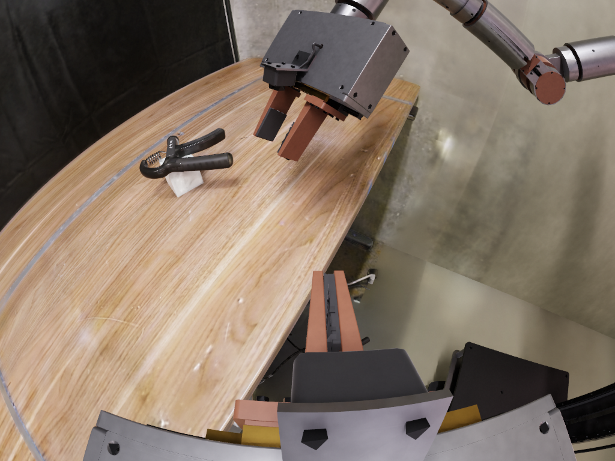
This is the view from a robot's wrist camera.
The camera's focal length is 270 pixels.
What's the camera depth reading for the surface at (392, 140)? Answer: about 20.8 inches
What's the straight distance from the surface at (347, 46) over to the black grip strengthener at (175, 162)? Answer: about 11.5 inches
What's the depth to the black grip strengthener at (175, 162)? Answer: about 14.4 inches
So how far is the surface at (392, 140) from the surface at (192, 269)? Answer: about 17.8 inches
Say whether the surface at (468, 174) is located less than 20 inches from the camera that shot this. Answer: nope
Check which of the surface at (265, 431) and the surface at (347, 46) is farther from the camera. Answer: the surface at (347, 46)
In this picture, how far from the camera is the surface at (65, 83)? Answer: about 16.4 inches
